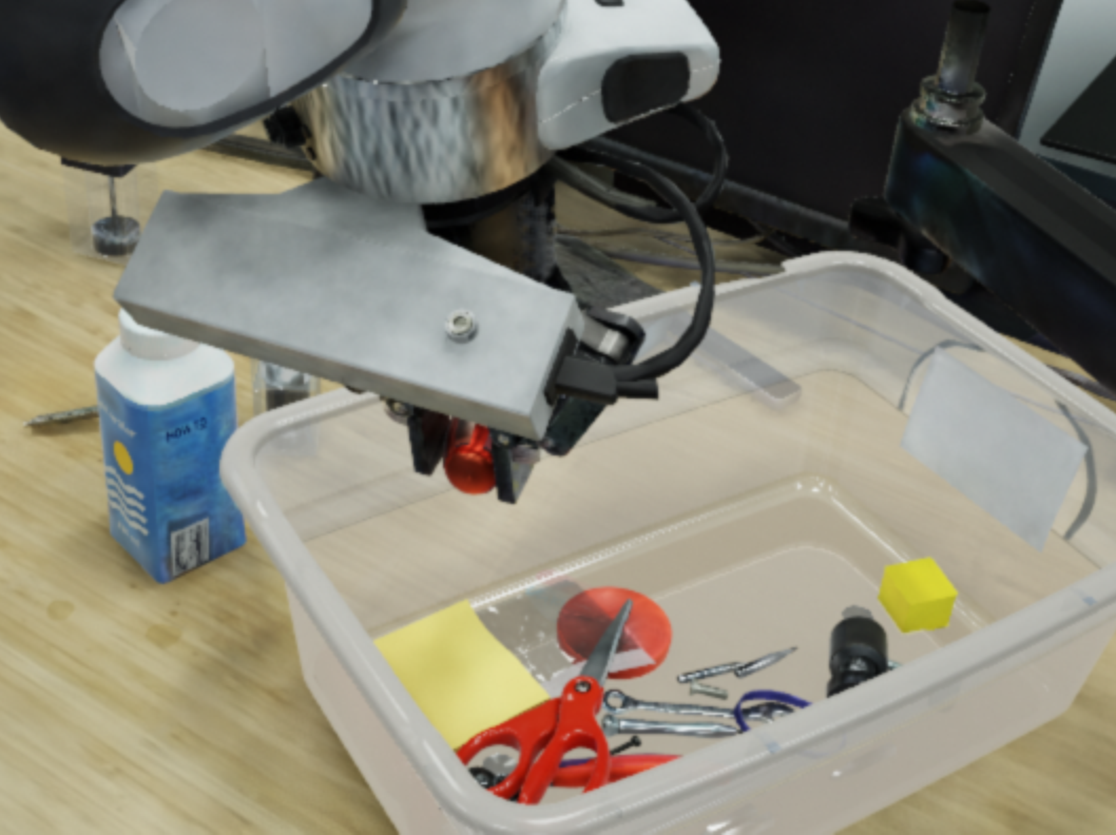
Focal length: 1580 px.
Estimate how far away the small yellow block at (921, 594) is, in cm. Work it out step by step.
Real size ≈ 3.9 cm
Edges: (882, 603), (955, 588)
Apparent size = √((955 - 882)² + (603 - 588)²) = 75 px
Distance = focal length · real size / apparent size = 1580 · 3.9 / 75 = 82.2 cm
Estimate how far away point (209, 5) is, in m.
0.362
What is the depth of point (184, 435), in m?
0.782
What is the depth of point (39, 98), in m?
0.367
